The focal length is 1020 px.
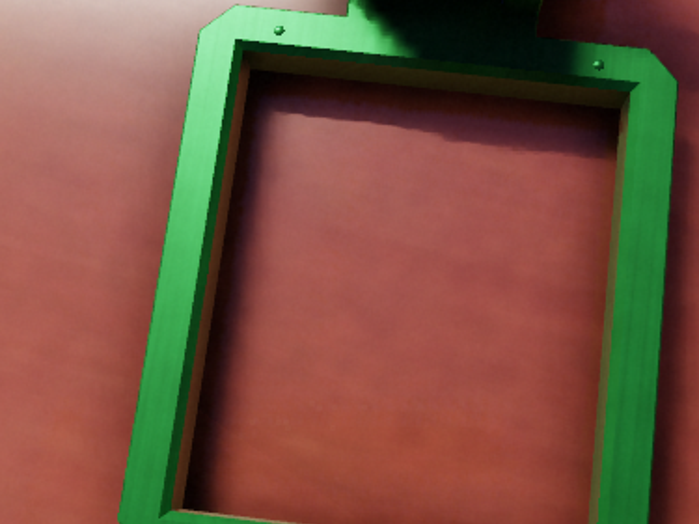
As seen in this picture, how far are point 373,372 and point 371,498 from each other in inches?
0.61

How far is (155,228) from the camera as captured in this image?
133 mm

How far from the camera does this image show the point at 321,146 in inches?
5.28

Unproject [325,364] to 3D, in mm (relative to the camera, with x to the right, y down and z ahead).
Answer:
(-3, 13, 128)

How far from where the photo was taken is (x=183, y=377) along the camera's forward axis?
120 mm

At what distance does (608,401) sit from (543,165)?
0.03 m

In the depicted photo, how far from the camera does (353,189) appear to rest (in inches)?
5.22

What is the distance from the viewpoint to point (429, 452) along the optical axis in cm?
12.5

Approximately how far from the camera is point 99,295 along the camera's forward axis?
132mm

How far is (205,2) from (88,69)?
1.8 centimetres

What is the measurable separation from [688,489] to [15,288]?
0.288ft

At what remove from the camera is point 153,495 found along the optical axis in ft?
0.39

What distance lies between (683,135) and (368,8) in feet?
0.14

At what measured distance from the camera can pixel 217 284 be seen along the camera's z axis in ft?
0.43

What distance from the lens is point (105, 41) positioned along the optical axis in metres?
0.14

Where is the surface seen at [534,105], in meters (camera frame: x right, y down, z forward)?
(0.024, -0.021, 0.134)

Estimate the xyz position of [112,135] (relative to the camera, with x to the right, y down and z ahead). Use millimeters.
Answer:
(-31, -17, 136)

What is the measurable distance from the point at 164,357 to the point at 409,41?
0.159 ft
